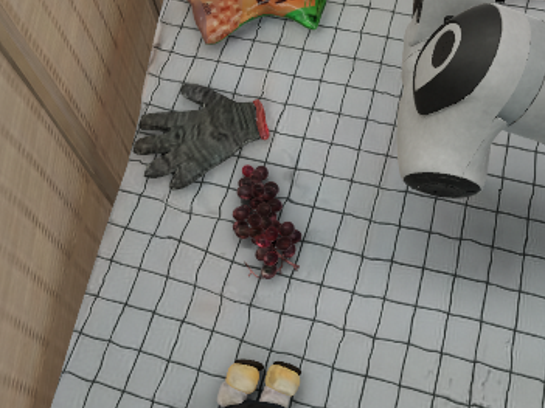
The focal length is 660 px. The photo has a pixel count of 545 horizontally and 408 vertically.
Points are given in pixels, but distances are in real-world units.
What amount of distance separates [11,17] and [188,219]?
31.8 cm

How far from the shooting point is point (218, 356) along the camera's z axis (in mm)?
762

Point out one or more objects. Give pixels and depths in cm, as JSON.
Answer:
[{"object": "grey knitted glove", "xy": [196, 135], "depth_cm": 87.4}]

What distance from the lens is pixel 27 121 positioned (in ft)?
2.64

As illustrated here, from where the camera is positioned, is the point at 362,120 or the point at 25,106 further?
the point at 362,120

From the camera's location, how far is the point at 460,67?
19.86 inches

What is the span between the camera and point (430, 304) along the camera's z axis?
76.1 centimetres

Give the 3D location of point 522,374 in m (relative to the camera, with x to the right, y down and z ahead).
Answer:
(0.274, 0.187, 0.719)

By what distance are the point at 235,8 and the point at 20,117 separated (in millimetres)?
338

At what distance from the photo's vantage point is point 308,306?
0.78m

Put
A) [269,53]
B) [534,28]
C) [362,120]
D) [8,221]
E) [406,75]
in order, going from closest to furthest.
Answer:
1. [534,28]
2. [406,75]
3. [8,221]
4. [362,120]
5. [269,53]

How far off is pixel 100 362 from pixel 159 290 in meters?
0.10

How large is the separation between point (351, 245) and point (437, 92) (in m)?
0.31

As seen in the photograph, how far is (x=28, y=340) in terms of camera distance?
0.79 meters

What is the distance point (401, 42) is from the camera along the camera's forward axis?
923 mm

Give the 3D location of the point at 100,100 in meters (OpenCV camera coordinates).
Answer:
(-0.275, -0.166, 1.058)

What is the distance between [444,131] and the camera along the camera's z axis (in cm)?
54.4

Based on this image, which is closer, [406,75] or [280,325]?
[406,75]
